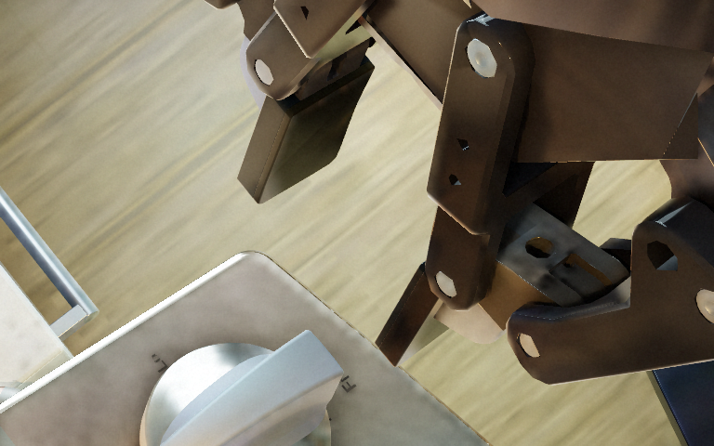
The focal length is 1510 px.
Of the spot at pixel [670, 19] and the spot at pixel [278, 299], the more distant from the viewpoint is the spot at pixel [278, 299].
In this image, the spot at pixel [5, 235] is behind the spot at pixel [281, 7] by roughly 1.14 m.
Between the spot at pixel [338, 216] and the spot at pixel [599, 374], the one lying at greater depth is the spot at pixel [338, 216].
